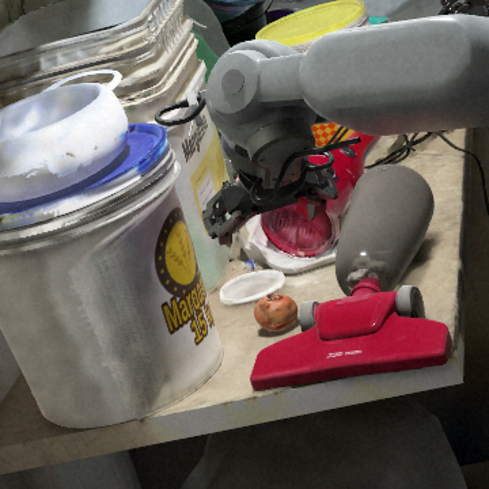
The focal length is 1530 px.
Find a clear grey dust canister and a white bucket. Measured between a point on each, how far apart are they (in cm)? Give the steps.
Clear grey dust canister: at (379, 224), depth ~ 180.3 cm
White bucket: at (131, 338), depth ~ 169.8 cm
Gap in the image plane ~ 31.5 cm
Depth gap = 180.3 - 169.8 = 10.5 cm
Straight-line distance = sqrt(gap in the image plane**2 + depth gap**2) = sqrt(31.5**2 + 10.5**2) = 33.2 cm
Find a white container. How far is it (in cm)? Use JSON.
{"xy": [22, 151], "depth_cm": 163.3}
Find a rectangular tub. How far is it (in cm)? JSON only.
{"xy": [63, 41], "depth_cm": 189.4}
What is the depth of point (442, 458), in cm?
184.4
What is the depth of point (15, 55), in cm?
190.8
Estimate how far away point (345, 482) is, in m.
1.791
